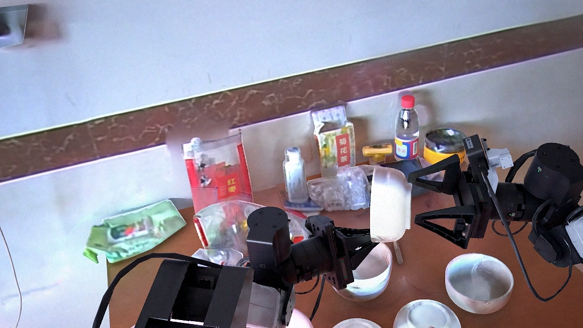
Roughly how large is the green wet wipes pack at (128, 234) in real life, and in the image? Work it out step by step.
Physical size: about 21.2 cm
Edges: (83, 248), (183, 218)
Size in the image = sqrt((183 - 83)^2 + (248 - 218)^2) = 104 px
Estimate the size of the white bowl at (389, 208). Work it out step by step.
Physical size: about 10.7 cm
Edges: (389, 241), (392, 168)
Size in the image = sqrt((392 - 389)^2 + (241 - 168)^2) = 73 px
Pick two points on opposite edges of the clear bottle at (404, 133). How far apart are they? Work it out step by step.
Physical size: about 5.4 cm
Edges: (395, 133), (418, 134)
Size in the image = sqrt((418 - 395)^2 + (134 - 133)^2) = 23 px
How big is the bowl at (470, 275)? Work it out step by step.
Physical size: about 11.4 cm
Edges: (445, 283), (514, 283)
Size in the image = 514 - 445 = 69 px
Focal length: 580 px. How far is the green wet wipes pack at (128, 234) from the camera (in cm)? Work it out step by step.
Distance = focal length * physical size / size in the image = 580 * 21.2 / 104 = 118.2 cm
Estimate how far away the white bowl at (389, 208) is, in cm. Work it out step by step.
Distance = focal length * physical size / size in the image = 580 * 10.7 / 73 = 85.0 cm
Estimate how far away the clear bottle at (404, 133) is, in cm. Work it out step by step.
Distance = focal length * physical size / size in the image = 580 * 5.4 / 23 = 136.2 cm
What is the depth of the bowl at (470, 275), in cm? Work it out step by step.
Distance = focal length * physical size / size in the image = 580 * 11.4 / 69 = 95.8 cm
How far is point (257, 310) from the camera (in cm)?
67.6
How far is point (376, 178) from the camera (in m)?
0.832
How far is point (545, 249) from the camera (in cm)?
79.5
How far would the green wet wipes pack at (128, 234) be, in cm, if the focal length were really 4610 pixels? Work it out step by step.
Distance = focal length * physical size / size in the image = 4610 * 21.2 / 104 = 939.7 cm
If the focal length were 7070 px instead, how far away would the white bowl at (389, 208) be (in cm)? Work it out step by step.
Distance = focal length * physical size / size in the image = 7070 * 10.7 / 73 = 1036.3 cm
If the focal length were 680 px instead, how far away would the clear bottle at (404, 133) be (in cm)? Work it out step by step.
Distance = focal length * physical size / size in the image = 680 * 5.4 / 23 = 159.7 cm
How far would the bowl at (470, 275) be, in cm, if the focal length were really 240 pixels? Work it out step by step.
Distance = focal length * physical size / size in the image = 240 * 11.4 / 69 = 39.7 cm
